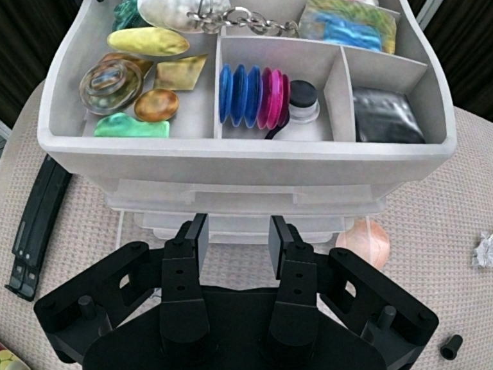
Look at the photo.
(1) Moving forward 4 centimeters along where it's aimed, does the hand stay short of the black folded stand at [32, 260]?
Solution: yep
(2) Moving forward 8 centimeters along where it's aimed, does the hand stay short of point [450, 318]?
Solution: nope
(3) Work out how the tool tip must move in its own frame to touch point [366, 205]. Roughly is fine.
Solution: 9 centimeters right, 1 centimeter up, 2 centimeters forward
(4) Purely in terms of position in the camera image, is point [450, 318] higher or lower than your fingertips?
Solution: lower
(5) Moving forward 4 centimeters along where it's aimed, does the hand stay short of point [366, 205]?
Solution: nope
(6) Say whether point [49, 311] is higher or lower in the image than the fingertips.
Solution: lower
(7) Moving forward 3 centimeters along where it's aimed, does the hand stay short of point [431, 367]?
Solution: nope
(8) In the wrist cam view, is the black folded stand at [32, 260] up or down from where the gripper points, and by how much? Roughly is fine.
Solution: 10 centimeters down
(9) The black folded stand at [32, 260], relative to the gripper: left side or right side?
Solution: left
